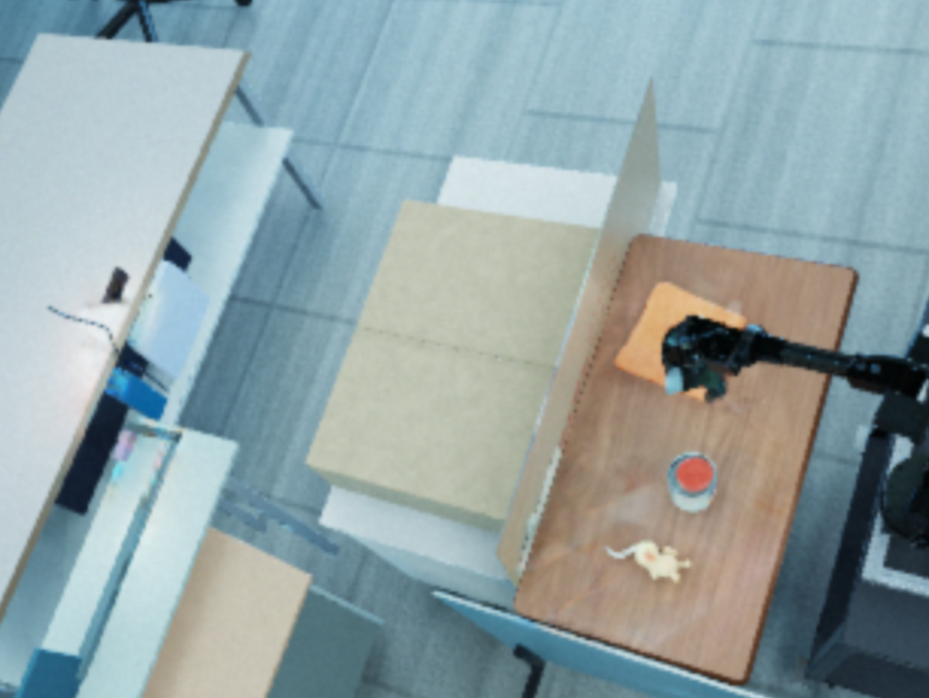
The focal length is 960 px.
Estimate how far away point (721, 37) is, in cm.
237.8
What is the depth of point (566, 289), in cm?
151.9
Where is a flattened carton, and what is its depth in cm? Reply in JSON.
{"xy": [523, 514], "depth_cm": 136.0}
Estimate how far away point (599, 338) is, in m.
1.50
